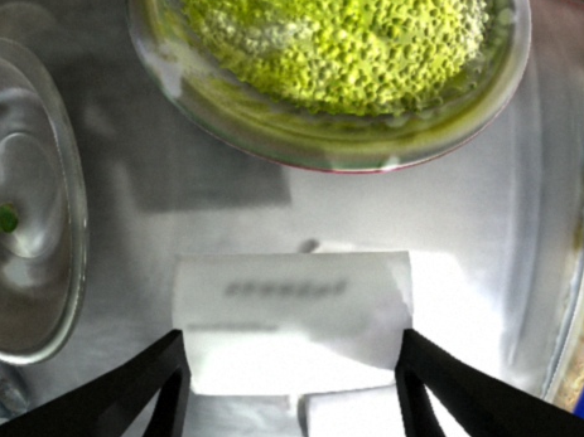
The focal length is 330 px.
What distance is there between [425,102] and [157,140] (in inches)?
5.25

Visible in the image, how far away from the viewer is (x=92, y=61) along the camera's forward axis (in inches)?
5.85

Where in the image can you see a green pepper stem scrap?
(6, 223)

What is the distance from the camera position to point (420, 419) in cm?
8.2

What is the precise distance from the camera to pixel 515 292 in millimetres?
178

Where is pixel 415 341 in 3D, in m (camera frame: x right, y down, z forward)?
(0.037, 0.036, 0.087)

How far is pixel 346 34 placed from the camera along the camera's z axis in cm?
11.0

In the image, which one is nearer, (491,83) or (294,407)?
(491,83)

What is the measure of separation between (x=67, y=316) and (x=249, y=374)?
0.095 meters

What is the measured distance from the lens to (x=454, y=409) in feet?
0.198

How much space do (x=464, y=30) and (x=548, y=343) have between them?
234mm

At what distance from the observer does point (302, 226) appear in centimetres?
16.8

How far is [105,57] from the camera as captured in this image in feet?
0.488

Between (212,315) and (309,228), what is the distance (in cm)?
8.3

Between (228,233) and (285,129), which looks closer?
(285,129)

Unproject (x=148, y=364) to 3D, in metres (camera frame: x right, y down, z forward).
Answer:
(-0.037, 0.037, 0.072)

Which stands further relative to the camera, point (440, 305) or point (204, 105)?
point (440, 305)

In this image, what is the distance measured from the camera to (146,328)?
0.179 metres
